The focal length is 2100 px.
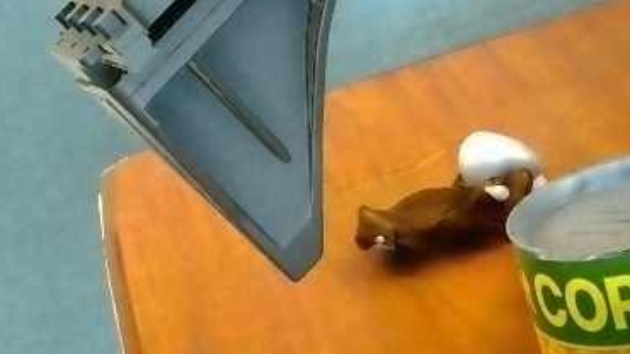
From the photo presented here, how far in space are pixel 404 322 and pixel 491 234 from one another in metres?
0.056

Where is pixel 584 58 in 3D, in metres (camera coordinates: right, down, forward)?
(0.112, -0.049, 0.876)

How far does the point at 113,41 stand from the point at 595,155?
27.2 cm

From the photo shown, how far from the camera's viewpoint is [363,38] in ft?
3.376

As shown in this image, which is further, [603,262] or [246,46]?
[246,46]

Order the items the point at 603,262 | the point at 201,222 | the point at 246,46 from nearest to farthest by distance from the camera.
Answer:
the point at 603,262 → the point at 246,46 → the point at 201,222

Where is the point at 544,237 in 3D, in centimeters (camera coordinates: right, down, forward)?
(6.5, 1.7, 59.7)

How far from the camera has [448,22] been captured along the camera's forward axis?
103.2cm

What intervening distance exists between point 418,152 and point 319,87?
23.3 centimetres

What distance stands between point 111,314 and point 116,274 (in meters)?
0.248

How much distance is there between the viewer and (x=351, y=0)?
1025mm

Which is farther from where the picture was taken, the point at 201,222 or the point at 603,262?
the point at 201,222

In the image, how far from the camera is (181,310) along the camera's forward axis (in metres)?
0.750

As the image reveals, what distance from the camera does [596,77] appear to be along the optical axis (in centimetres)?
85.1

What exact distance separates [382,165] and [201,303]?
0.372 feet

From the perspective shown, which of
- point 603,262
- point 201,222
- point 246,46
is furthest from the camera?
point 201,222

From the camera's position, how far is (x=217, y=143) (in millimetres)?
600

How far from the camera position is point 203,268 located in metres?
0.782

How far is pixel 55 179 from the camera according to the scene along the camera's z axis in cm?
102.6

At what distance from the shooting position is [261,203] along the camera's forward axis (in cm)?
60.8

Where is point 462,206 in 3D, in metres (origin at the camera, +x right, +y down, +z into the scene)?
(0.051, 0.010, 0.724)

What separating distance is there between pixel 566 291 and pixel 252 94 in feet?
0.349
